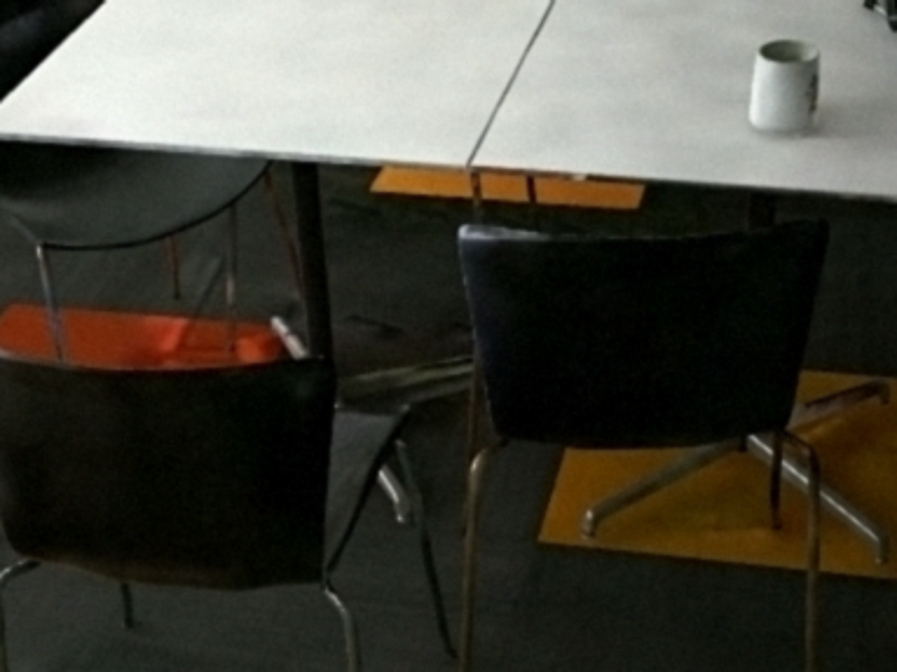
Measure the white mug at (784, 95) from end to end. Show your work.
True span: about 13.7 cm
Endpoints: (784, 40), (784, 133)
Span in pixels = 133 - 40 = 93 px
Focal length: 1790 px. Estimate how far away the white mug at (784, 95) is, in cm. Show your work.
Depth = focal length * true span / span in pixels = 1790 * 13.7 / 93 = 263.7 cm
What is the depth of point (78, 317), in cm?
367.8
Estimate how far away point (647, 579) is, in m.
2.929
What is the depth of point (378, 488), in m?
3.161
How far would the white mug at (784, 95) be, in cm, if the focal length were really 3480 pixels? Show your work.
Depth = focal length * true span / span in pixels = 3480 * 13.7 / 93 = 512.6 cm
